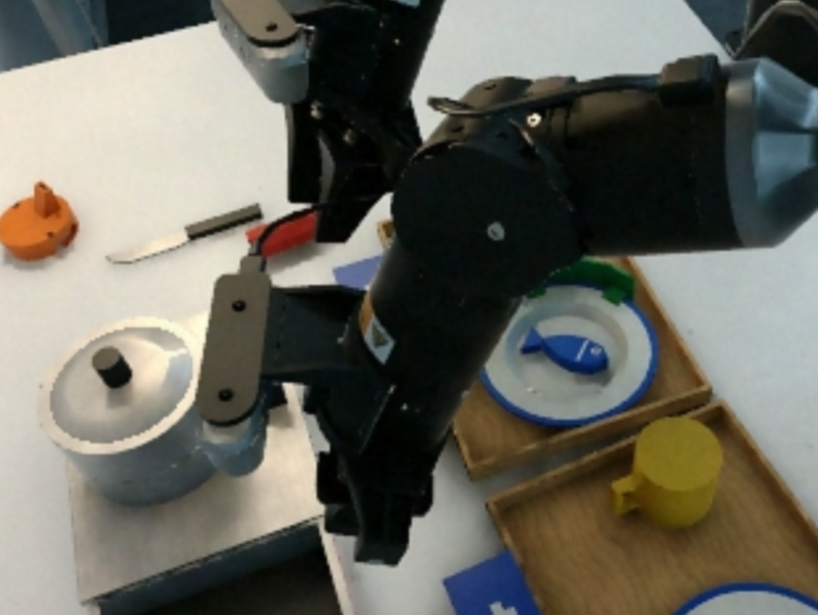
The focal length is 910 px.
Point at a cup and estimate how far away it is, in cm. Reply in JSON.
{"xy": [687, 450], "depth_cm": 52.5}
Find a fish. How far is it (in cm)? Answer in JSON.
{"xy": [560, 352], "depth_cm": 61.3}
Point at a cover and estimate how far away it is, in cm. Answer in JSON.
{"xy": [120, 418], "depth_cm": 48.7}
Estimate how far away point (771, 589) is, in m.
0.505
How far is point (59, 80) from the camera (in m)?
0.881
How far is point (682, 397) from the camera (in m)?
0.586
